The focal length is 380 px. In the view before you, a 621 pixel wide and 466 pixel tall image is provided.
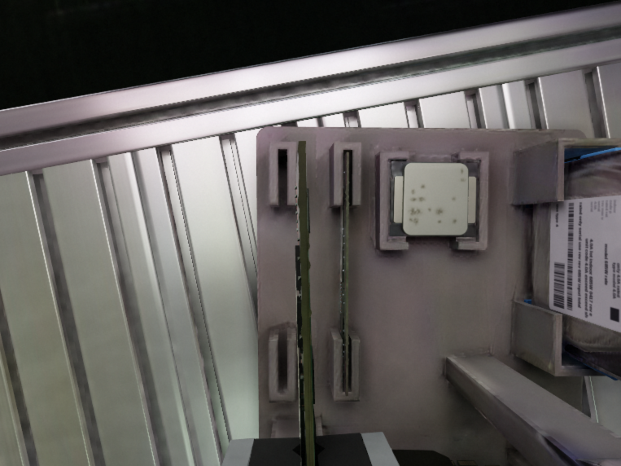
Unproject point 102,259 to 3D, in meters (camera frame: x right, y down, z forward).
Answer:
(-0.130, 0.017, 0.240)

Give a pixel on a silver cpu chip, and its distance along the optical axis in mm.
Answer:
(450, 202), 227 mm

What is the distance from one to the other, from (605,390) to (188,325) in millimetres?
279

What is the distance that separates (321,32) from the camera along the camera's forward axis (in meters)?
1.066

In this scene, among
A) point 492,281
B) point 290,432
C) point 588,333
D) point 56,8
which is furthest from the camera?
point 56,8

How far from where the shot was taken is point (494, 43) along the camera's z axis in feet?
0.811

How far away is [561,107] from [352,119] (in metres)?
0.136

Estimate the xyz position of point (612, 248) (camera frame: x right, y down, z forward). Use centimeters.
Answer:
(13.7, 0.7, 17.5)

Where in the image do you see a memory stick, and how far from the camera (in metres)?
[345,223], 0.213 metres

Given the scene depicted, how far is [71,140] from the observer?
0.780 ft

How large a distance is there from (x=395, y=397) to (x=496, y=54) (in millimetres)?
237

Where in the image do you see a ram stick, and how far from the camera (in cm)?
[308,424], 6.8 cm

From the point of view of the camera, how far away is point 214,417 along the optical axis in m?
0.258

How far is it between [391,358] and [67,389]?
205mm

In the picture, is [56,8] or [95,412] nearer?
[95,412]

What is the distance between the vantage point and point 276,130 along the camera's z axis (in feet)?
0.774

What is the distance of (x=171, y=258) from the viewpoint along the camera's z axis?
0.242m

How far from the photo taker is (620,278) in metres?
0.171

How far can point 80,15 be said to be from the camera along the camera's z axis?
3.404ft

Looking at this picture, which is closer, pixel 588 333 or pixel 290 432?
pixel 588 333
